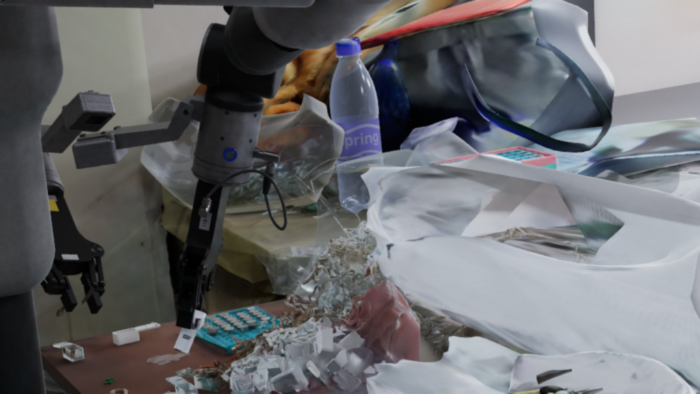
I need to know: is the white case @ (182,347) over 110 cm from the camera?
A: No
B: Yes

B

Let me know the depth of pixel (111,159).
A: 186 cm
B: 107 cm

A

How far does the white case @ (182,347) sit from pixel (111,159)?
A: 12 cm
B: 20 cm

B

